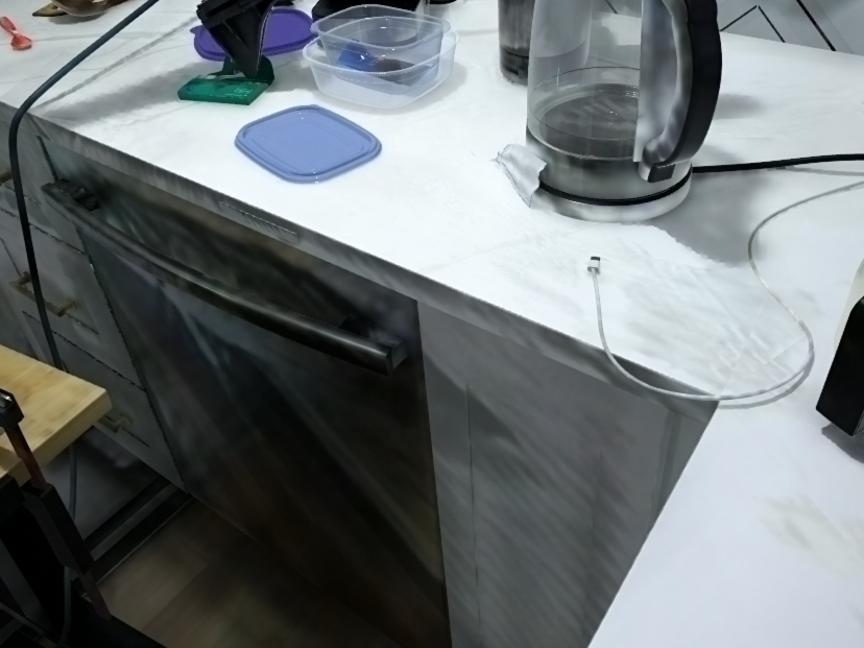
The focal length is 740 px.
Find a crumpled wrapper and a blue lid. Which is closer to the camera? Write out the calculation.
Crumpled wrapper: at (520, 158), depth ≈ 68.7 cm
Blue lid: at (298, 141), depth ≈ 79.0 cm
Comparison: 68.7 < 79.0
Closer to the camera: crumpled wrapper
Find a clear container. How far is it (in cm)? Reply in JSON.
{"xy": [349, 80], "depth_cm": 83.2}
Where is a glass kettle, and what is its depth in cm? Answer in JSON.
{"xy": [609, 143], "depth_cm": 60.7}
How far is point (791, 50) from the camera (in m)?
0.938
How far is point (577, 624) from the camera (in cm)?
77.5
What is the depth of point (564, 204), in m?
0.652
